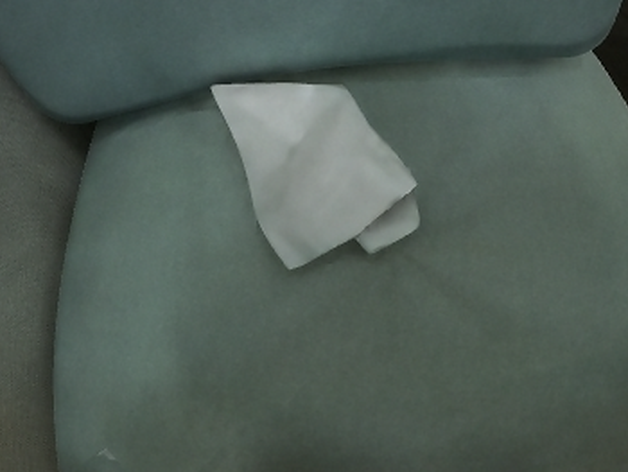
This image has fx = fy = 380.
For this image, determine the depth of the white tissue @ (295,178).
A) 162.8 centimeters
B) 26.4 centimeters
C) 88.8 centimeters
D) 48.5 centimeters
B) 26.4 centimeters
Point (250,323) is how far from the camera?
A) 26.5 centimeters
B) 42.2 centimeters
A) 26.5 centimeters
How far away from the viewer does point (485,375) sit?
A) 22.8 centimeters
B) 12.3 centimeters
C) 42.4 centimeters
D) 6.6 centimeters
A) 22.8 centimeters
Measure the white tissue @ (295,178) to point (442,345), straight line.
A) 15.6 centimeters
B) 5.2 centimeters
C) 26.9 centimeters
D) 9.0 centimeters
A) 15.6 centimeters
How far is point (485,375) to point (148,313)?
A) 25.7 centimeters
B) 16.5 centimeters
A) 25.7 centimeters
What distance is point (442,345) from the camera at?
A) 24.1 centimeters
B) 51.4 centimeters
A) 24.1 centimeters
